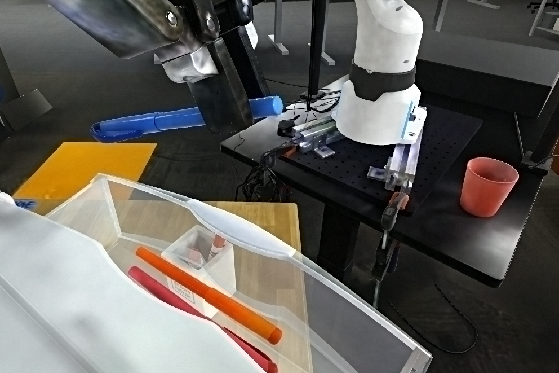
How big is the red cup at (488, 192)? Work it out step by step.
Actual size: about 10.3 cm
Opposite edges: (483, 217), (495, 159)
Size in pixels = sqrt((495 - 483)^2 + (217 - 159)^2) = 59 px
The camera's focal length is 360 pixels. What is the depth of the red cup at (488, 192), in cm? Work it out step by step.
Distance from the camera = focal length * actual size / size in pixels = 360 * 10.3 / 59 = 62.8 cm
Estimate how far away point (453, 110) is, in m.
0.978
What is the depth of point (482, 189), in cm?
59.4
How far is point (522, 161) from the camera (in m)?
0.746
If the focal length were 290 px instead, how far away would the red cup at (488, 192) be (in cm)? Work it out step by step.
Distance from the camera = focal length * actual size / size in pixels = 290 * 10.3 / 59 = 50.6 cm
